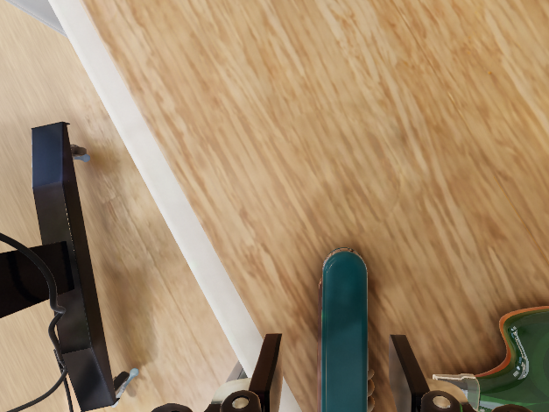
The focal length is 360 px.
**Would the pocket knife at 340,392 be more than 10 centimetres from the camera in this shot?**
Yes

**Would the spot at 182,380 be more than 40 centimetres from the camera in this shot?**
Yes

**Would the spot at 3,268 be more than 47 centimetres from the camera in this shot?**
Yes

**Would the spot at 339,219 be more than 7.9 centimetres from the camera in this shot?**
Yes

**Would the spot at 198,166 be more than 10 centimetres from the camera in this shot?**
Yes

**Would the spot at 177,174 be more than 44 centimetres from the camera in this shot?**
No

